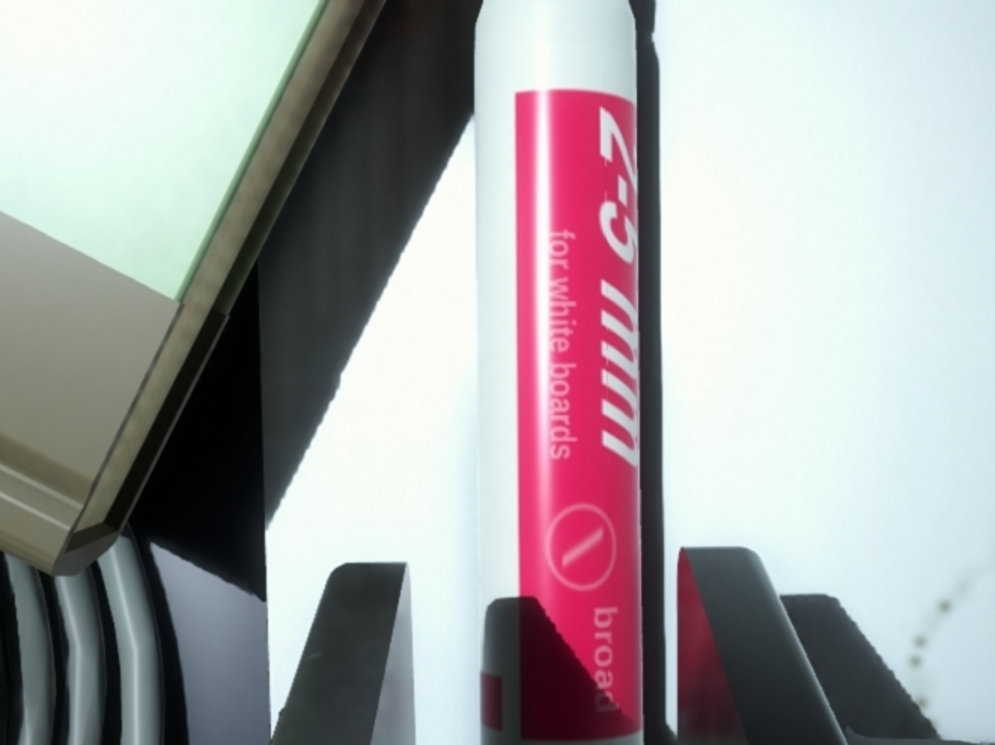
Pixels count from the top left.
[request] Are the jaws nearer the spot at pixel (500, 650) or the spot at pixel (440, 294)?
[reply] The spot at pixel (500, 650)
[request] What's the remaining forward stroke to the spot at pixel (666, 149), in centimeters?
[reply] Approximately 5.0 cm
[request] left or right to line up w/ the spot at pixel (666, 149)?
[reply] Right
